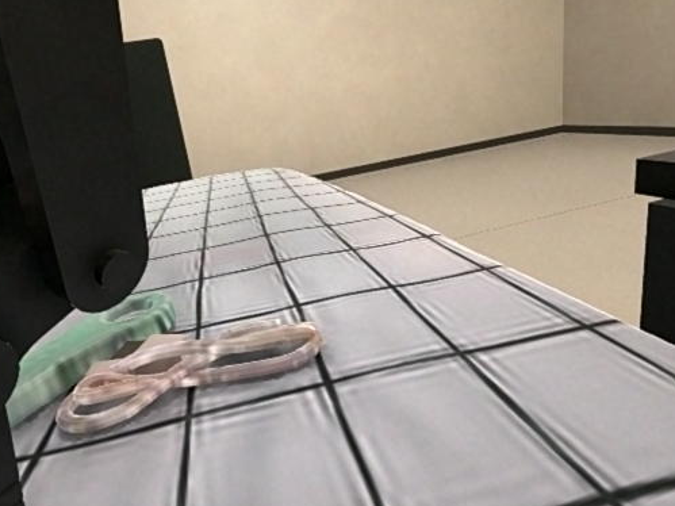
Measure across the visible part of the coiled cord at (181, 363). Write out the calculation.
Physical span ≈ 7.5 cm
Edges: (62, 401), (313, 322)
Span in the image = √((313 − 62)² + (401 − 322)²) = 263 px
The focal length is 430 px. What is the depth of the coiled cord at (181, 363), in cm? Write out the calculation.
Depth = focal length × physical span ÷ span in the image = 430 × 7.5 ÷ 263 = 12.3 cm
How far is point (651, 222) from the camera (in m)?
0.21
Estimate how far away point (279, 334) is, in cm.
12.7
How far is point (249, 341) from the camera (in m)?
0.12
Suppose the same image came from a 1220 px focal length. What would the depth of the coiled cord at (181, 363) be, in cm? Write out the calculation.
Depth = focal length × physical span ÷ span in the image = 1220 × 7.5 ÷ 263 = 34.8 cm
